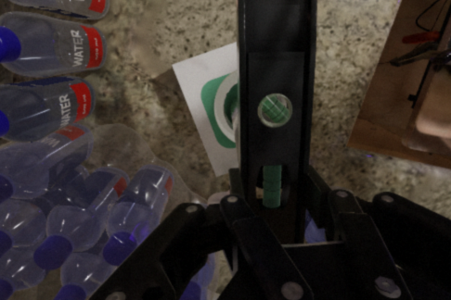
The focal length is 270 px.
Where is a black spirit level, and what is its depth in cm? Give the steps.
Location: (287, 30)
Opposite edges: (237, 107), (312, 107)
Size in the image = 312 - 237 = 75 px
Physical size: about 4.0 cm
Distance from the camera = focal length * physical size / size in the image = 270 * 4.0 / 75 = 14.4 cm
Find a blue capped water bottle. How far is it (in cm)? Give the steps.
Location: (46, 53)
Opposite edges: (46, 76), (53, 17)
Size in the image = sqrt((53 - 46)^2 + (76 - 17)^2) = 59 px
Physical size: about 6.0 cm
Distance from the camera = focal length * physical size / size in the image = 270 * 6.0 / 59 = 27.5 cm
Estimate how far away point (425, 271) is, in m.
0.108
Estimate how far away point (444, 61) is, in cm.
42.9
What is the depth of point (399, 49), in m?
1.256
